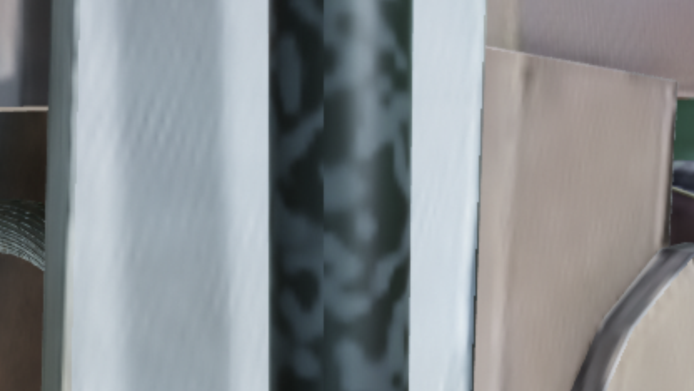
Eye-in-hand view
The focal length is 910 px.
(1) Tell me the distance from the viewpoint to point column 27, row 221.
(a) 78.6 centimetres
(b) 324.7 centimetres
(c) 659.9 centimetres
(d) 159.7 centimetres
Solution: a
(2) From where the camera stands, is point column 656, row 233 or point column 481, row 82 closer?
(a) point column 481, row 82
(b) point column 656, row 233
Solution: a
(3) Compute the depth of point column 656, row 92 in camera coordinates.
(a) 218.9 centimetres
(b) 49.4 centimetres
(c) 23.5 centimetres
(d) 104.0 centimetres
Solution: c
